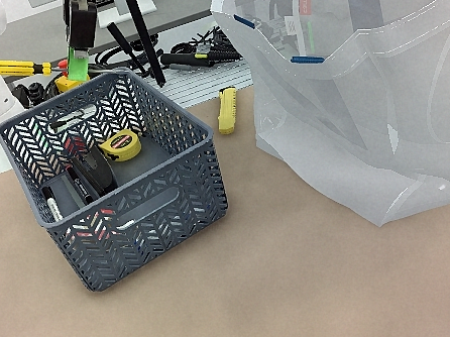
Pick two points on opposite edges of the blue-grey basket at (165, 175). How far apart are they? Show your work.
Real size ≈ 21.9 cm
Edge pixels: (34, 215), (210, 127)
Size in pixels = √((210 − 34)² + (215 − 127)²) = 197 px
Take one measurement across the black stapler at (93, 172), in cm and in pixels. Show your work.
Real size ≈ 4.5 cm
Edge pixels: (83, 179), (109, 164)
Size in pixels = √((109 − 83)² + (179 − 164)²) = 30 px
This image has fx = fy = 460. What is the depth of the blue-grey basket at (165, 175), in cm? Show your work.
Distance from the camera = focal length × real size / size in pixels = 460 × 21.9 / 197 = 51.1 cm
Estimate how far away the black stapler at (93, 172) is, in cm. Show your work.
Distance from the camera = focal length × real size / size in pixels = 460 × 4.5 / 30 = 69.0 cm
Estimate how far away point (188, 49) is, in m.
1.30
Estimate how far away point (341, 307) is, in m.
0.45
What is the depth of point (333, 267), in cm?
49.2
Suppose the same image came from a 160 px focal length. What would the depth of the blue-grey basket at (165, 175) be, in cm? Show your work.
Distance from the camera = focal length × real size / size in pixels = 160 × 21.9 / 197 = 17.8 cm
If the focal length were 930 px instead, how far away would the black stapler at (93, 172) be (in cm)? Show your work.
Distance from the camera = focal length × real size / size in pixels = 930 × 4.5 / 30 = 139.5 cm
